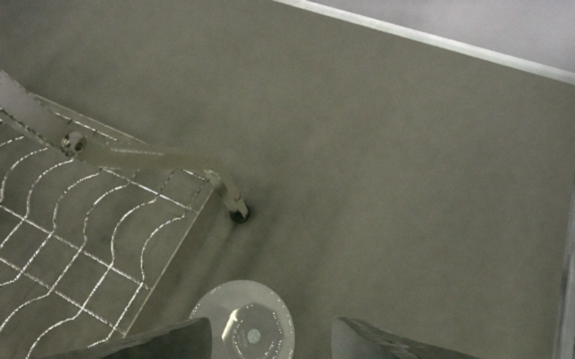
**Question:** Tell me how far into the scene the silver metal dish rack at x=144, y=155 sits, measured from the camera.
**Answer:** 165 millimetres

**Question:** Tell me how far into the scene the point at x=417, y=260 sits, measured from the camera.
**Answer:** 348 millimetres

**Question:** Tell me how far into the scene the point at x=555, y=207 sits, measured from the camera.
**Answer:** 366 millimetres

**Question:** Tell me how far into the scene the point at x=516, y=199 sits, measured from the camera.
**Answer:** 372 millimetres

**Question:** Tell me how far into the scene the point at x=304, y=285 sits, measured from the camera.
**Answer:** 342 millimetres

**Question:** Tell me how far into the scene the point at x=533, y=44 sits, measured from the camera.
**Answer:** 451 millimetres

